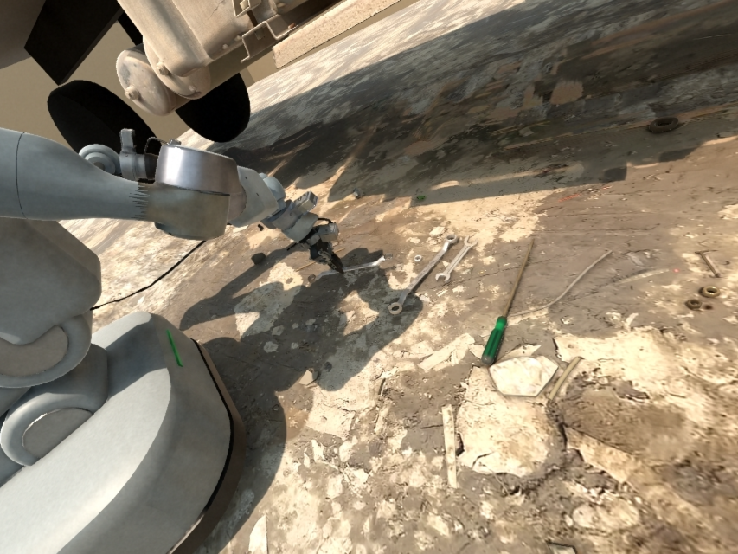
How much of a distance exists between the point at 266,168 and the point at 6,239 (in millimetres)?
1876

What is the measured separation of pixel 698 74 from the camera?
103.2 centimetres

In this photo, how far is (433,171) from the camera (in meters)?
1.221

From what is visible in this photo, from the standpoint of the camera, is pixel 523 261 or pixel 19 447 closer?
pixel 19 447

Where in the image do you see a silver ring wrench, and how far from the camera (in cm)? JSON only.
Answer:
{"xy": [426, 268], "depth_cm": 85.4}

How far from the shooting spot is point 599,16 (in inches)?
65.32

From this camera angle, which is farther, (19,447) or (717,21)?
(717,21)

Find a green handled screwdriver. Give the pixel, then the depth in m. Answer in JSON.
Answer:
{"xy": [497, 335], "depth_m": 0.644}

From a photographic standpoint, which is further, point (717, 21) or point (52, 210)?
point (717, 21)

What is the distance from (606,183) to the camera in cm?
85.6

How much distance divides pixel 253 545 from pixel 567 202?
1.007 meters

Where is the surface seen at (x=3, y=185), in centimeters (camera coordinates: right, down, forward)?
(-34.2, -8.5, 26.9)

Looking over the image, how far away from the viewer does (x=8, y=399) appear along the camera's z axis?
1.487 ft

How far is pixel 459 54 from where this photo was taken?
7.083 feet

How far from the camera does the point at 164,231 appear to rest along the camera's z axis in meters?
0.378

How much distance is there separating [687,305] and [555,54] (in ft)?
4.817

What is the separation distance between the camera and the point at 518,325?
667 millimetres

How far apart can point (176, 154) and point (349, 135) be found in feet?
5.575

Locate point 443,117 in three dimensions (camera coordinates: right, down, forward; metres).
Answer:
(0.337, -0.747, 1.545)
